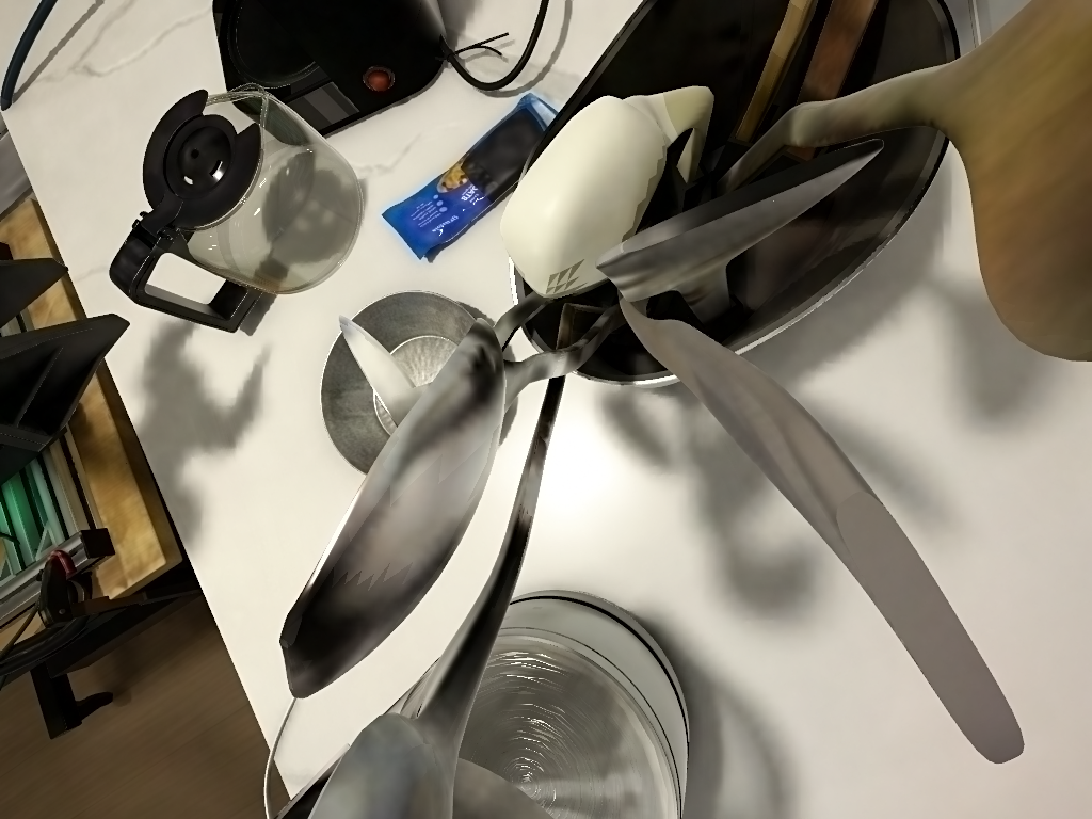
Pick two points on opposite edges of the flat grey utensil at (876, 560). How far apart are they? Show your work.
True span ≈ 9.4 cm
Edge pixels: (679, 320), (1022, 737)
Span in pixels = √((1022 - 679)² + (737 - 320)²) = 540 px
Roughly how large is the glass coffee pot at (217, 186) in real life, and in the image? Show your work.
True span ≈ 16.7 cm
Edge pixels: (211, 327), (280, 101)
Span in pixels = √((280 - 211)² + (327 - 101)²) = 236 px
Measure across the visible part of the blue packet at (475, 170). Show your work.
True span ≈ 4.2 cm
Edge pixels: (463, 155), (498, 198)
Span in pixels = √((498 - 463)² + (198 - 155)²) = 55 px
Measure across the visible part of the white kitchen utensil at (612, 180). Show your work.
True span ≈ 4.0 cm
Edge pixels: (558, 133), (645, 210)
Span in pixels = √((645 - 558)² + (210 - 133)²) = 116 px
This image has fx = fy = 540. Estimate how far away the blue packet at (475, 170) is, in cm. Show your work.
Depth = focal length · true span / span in pixels = 540 · 4.2 / 55 = 41.2 cm
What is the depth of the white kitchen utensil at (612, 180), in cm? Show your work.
Depth = focal length · true span / span in pixels = 540 · 4.0 / 116 = 18.6 cm
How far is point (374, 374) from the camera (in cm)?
14.3
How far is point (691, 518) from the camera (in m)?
0.340
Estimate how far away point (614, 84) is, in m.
0.240
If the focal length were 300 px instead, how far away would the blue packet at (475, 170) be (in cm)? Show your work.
Depth = focal length · true span / span in pixels = 300 · 4.2 / 55 = 22.9 cm
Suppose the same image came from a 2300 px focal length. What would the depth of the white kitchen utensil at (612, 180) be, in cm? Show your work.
Depth = focal length · true span / span in pixels = 2300 · 4.0 / 116 = 79.3 cm
